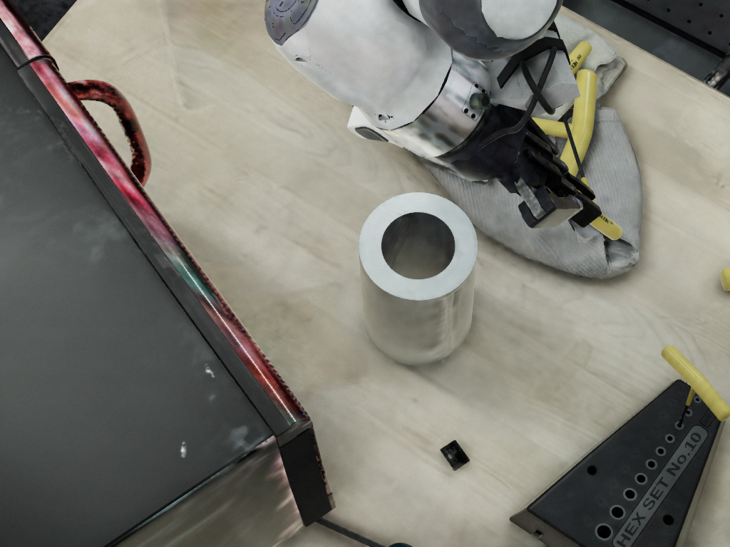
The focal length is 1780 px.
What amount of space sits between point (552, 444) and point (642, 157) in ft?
0.999

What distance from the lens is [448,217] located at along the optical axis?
151.1 centimetres

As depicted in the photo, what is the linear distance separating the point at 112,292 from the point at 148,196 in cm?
8.6

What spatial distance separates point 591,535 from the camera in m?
1.505

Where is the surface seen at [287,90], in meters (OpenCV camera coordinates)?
(-0.076, -0.180, 1.741)

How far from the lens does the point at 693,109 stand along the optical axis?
5.651 ft

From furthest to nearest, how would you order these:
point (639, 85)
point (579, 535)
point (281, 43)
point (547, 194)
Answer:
point (639, 85) > point (579, 535) > point (547, 194) > point (281, 43)

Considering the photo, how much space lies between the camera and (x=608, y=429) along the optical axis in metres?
1.593

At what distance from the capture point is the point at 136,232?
1.360 m

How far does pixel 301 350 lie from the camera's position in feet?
5.348

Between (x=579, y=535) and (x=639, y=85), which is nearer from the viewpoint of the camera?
(x=579, y=535)

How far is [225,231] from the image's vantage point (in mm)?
1680

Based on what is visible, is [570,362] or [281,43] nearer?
[281,43]

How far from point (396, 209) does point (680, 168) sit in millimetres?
332

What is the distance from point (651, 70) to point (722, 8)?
196 millimetres

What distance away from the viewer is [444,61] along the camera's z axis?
130.2cm

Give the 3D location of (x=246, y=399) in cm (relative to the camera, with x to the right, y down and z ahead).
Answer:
(-8.7, 9.3, 130.6)

